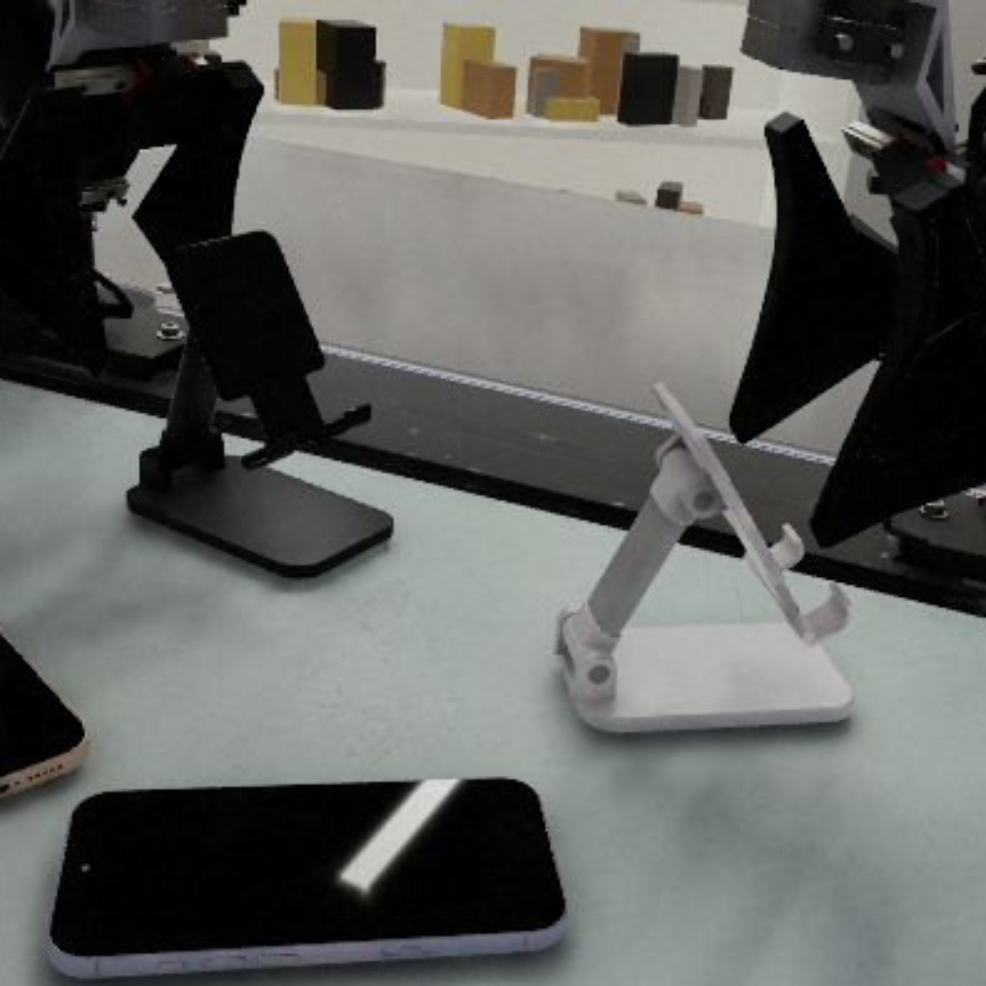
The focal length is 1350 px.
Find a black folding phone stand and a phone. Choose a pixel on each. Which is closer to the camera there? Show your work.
Black folding phone stand: at (245, 332), depth ≈ 57.6 cm
Phone: at (312, 890), depth ≈ 39.4 cm
Compare the depths: 39.4 < 57.6
Answer: phone
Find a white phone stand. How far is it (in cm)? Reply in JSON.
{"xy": [730, 688], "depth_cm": 51.6}
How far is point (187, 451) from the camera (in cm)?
62.9
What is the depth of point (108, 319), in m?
0.788
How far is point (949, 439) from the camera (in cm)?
44.6
